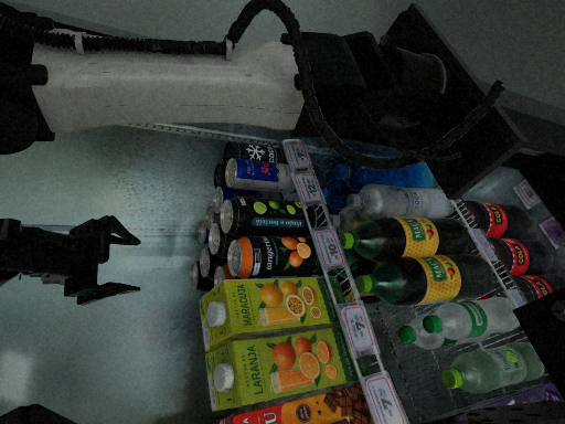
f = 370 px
| viewer distance to the spot at (x=435, y=168) (millimeters) | 360 |
| the green juice carton at (x=327, y=366) distance from lens (millimeters) | 492 |
| distance camera to the white price tag at (x=337, y=256) (millimeters) | 576 |
| depth order the chocolate drink price tag at (x=385, y=402) vs the clear bottle at (x=492, y=311) - farther | clear bottle |
| the spot at (x=337, y=221) distance from lens (millimeters) | 793 |
| the dark green soda bottles at (x=456, y=268) depth value (millimeters) | 692 |
| estimated 3D distance, the white price tag at (x=337, y=256) to the chocolate drink price tag at (x=385, y=402) (millimeters) | 206 |
